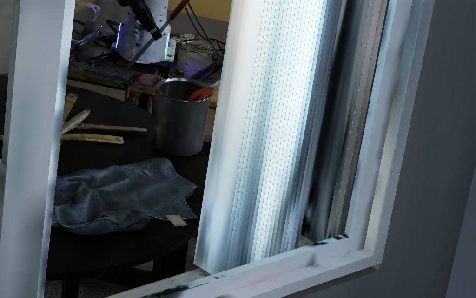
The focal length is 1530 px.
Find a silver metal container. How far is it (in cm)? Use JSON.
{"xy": [182, 131], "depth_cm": 384.0}
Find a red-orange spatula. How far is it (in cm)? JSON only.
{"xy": [207, 91], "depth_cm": 378.6}
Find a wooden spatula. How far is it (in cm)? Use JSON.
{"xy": [75, 121], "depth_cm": 388.5}
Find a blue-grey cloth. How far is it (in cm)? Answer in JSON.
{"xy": [87, 200], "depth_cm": 352.7}
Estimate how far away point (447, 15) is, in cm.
305.4
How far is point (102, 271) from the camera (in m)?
3.322
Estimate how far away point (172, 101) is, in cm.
380.9
